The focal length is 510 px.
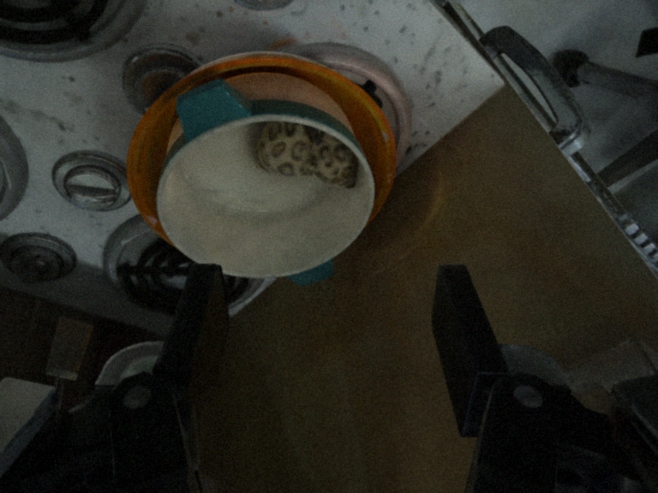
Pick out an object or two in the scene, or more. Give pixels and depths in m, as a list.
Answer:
- hob knob [96, 188]: 0.354 m
- chair [640, 86]: 0.956 m

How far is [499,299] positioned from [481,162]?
0.10 m

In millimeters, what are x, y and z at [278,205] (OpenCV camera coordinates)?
(-37, -29, 372)

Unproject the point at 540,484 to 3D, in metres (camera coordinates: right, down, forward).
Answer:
(0.032, 0.036, 0.077)

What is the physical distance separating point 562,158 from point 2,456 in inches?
11.97

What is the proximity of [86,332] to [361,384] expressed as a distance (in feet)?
0.68

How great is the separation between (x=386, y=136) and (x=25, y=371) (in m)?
0.33

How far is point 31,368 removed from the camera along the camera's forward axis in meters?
0.41

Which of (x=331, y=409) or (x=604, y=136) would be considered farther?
(x=604, y=136)

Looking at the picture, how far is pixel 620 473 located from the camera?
0.280 ft

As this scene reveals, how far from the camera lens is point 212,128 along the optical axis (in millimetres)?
252

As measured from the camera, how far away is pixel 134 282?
1.445 feet

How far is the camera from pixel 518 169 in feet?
1.06

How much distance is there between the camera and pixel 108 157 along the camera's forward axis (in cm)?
35.1

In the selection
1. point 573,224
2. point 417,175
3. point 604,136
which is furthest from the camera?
point 604,136

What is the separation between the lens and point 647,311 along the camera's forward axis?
23.8 centimetres

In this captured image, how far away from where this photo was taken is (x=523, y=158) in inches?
12.75

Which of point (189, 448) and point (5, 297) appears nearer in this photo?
point (189, 448)
